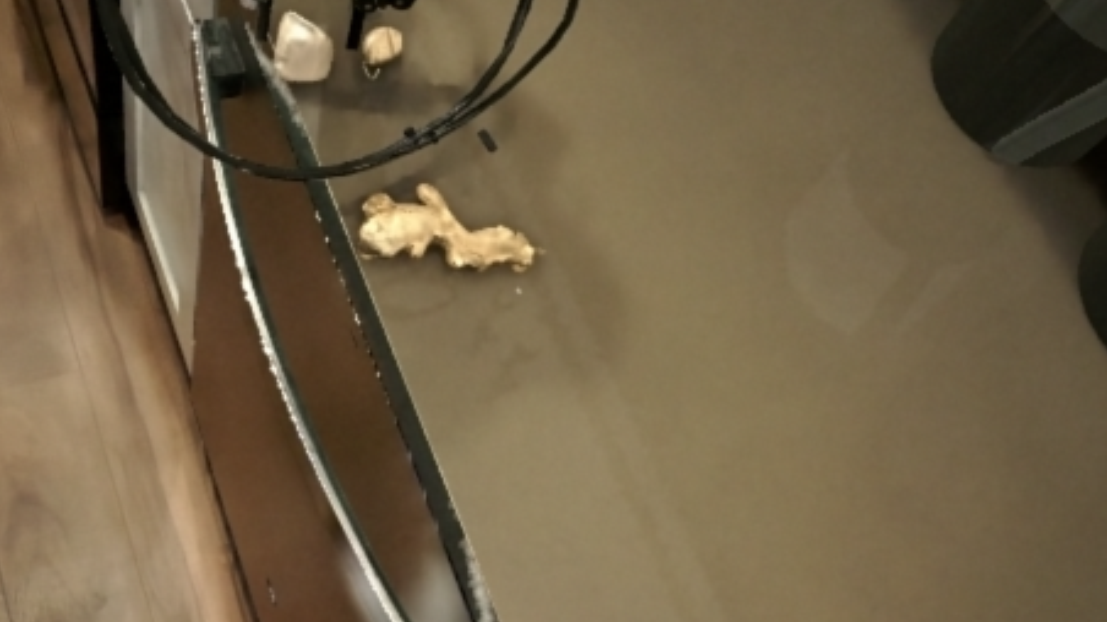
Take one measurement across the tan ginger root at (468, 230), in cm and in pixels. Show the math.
Physical size ≈ 9.6 cm
Edge pixels: (365, 217), (526, 238)
Size in the image = √((526 - 365)² + (238 - 217)²) = 162 px
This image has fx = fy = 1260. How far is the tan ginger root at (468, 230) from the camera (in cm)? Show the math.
Distance = focal length × physical size / size in the image = 1260 × 9.6 / 162 = 74.7 cm
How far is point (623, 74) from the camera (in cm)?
85.8
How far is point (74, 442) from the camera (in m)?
1.584
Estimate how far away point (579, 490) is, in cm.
70.2
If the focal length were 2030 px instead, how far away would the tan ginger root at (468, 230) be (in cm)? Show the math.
Distance = focal length × physical size / size in the image = 2030 × 9.6 / 162 = 120.3 cm
